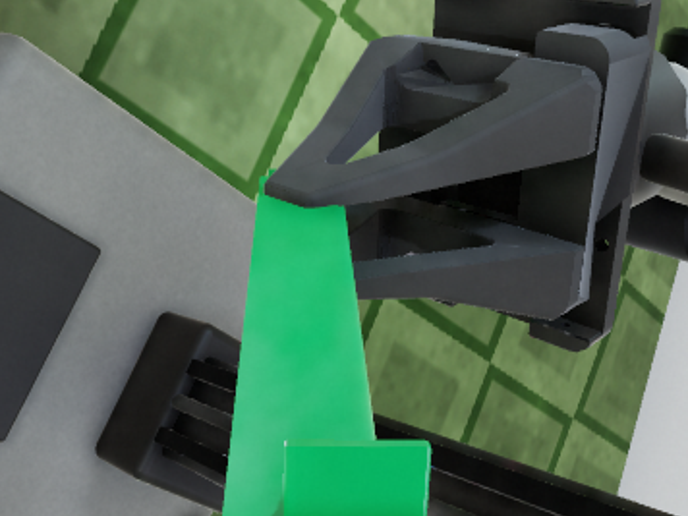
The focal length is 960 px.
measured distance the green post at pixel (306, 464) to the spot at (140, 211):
885 millimetres.
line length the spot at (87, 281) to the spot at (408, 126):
704 millimetres.
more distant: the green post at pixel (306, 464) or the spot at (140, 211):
The spot at (140, 211).
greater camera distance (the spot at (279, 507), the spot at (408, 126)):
The spot at (408, 126).
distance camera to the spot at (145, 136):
938 millimetres.
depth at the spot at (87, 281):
906 millimetres.
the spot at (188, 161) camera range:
981 millimetres.
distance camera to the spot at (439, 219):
260 millimetres.
